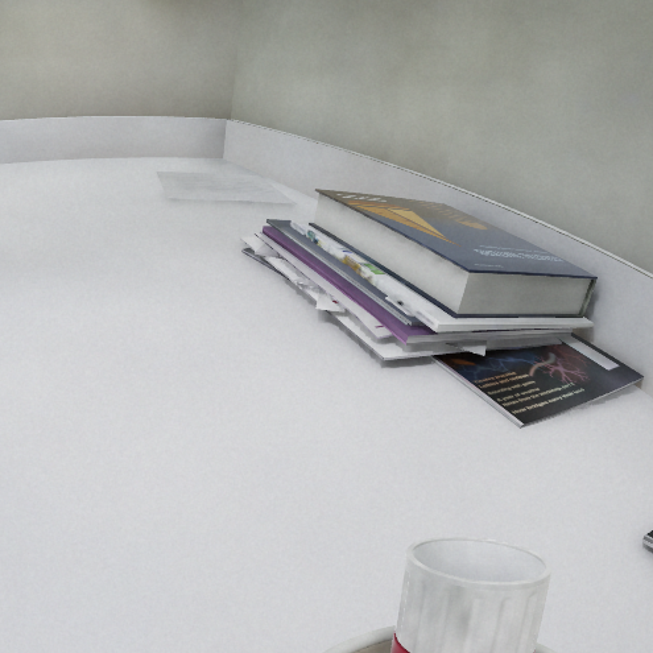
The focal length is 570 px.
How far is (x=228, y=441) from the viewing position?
1.025 feet

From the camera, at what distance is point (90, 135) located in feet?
3.961

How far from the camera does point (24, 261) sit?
1.759ft

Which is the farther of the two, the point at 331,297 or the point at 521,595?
the point at 331,297

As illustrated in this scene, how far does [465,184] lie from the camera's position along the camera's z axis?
28.65 inches

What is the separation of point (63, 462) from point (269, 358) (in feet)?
0.595

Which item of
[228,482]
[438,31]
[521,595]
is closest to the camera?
[521,595]

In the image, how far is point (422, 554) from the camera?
109 mm

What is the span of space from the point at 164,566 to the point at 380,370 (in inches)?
9.69

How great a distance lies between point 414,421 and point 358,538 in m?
0.124

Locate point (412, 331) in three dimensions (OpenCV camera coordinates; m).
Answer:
(0.066, 0.003, 0.439)

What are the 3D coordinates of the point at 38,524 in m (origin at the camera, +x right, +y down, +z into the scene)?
(-0.130, 0.088, 0.224)

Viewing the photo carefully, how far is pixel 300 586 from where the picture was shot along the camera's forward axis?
0.737 ft

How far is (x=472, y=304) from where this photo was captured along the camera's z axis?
45.1cm

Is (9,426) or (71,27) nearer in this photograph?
(9,426)

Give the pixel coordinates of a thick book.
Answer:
[404,247]

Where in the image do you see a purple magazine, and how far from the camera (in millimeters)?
(397,329), 441 millimeters

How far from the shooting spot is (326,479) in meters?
0.297

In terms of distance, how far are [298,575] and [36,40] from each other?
1.301 m
